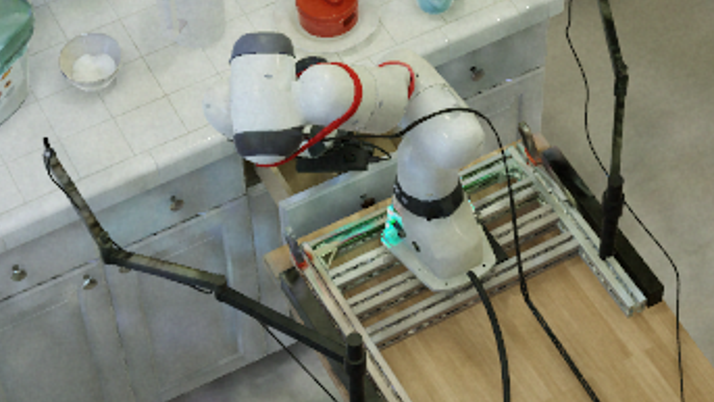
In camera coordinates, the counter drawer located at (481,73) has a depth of 13 feet.
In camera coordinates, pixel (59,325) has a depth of 13 feet.
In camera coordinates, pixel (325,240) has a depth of 12 feet.
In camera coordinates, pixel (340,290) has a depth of 12 feet.
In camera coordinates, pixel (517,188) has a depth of 12 feet.
